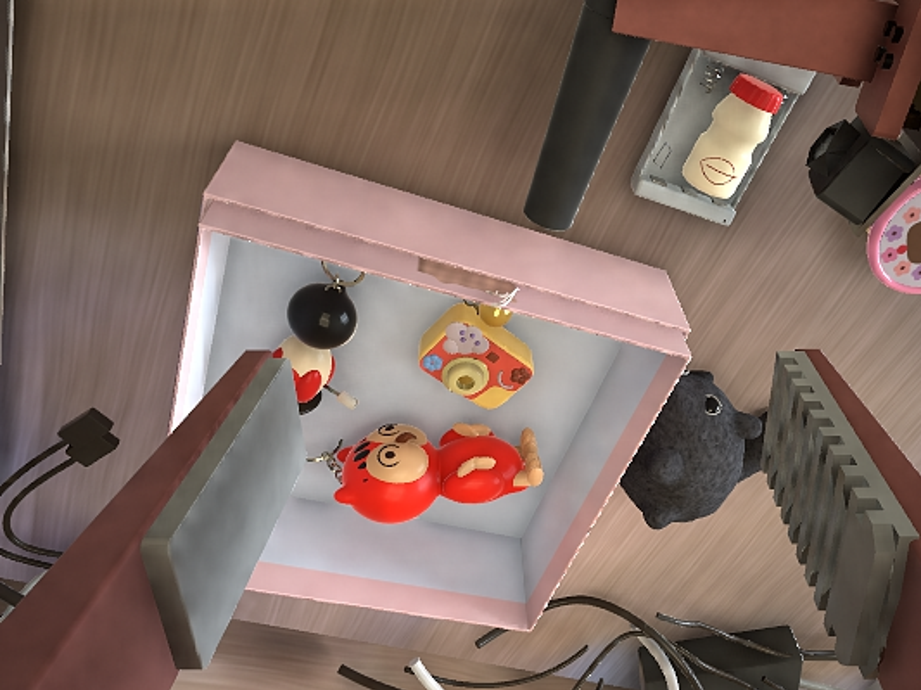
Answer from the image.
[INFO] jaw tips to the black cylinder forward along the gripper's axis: 135 millimetres
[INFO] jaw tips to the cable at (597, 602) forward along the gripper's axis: 278 millimetres
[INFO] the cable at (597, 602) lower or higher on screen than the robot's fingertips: lower
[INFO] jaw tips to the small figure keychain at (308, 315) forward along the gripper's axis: 205 millimetres
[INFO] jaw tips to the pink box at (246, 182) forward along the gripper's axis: 190 millimetres
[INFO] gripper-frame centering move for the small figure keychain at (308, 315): left 102 millimetres; down 79 millimetres
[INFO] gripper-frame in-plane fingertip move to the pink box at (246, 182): left 112 millimetres; down 17 millimetres
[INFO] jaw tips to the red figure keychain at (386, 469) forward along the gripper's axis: 206 millimetres
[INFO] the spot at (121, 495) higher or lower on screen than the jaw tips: lower
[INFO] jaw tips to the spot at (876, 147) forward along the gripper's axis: 124 millimetres
